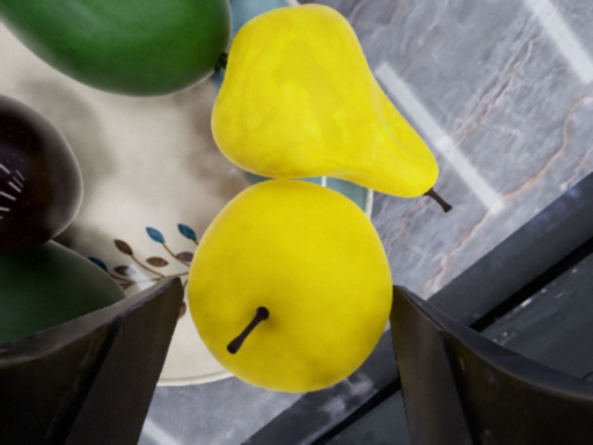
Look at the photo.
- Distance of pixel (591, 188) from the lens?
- 18.9 cm
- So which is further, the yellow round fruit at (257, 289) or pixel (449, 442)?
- The yellow round fruit at (257, 289)
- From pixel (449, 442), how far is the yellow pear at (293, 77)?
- 10.8 cm
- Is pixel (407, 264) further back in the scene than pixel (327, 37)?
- Yes
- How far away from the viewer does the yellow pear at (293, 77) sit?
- 10.7 cm
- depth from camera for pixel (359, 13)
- 16.1 cm
